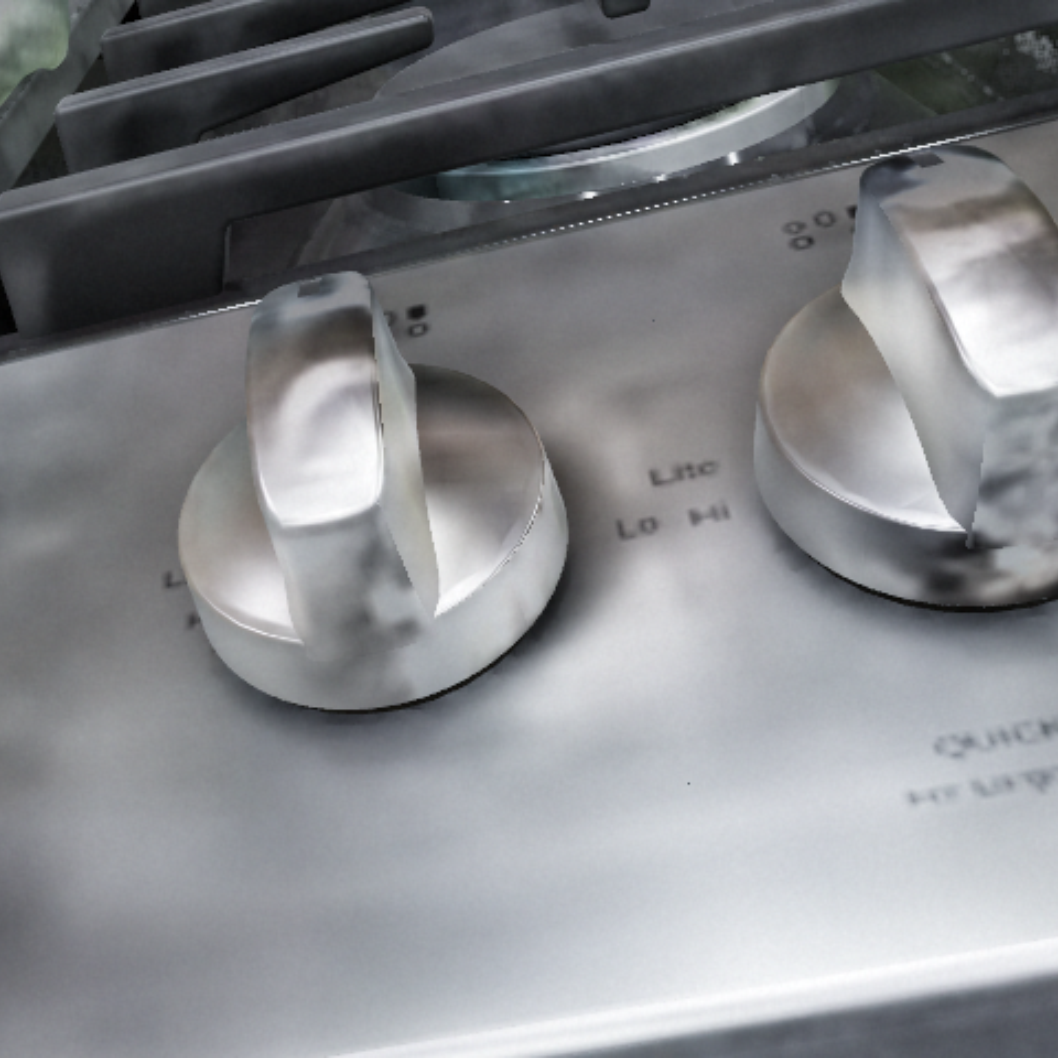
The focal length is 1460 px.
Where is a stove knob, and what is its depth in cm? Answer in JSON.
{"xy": [990, 422], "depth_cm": 15.4}
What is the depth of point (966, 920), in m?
0.152
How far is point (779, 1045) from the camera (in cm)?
15.2
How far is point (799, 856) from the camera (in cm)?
16.0
